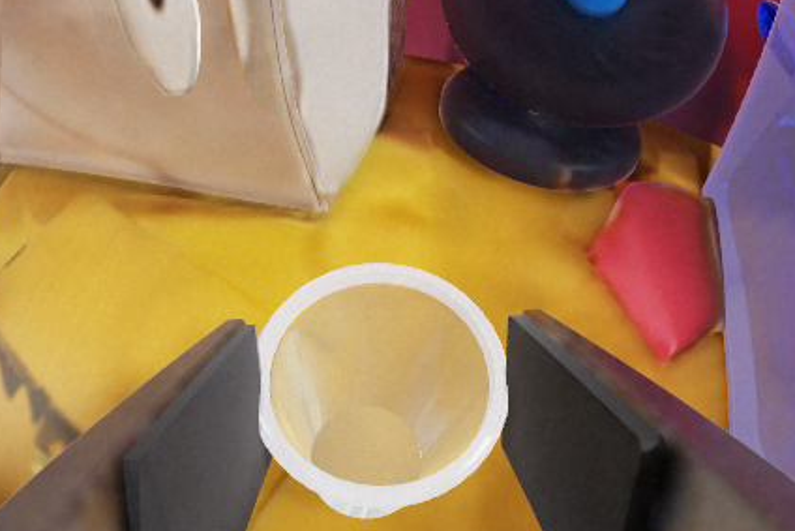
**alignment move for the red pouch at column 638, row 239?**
Shift 109 mm to the right and 24 mm up.

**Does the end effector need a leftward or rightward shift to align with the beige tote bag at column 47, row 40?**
Left, I think.

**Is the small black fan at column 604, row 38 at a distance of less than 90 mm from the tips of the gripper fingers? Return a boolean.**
false

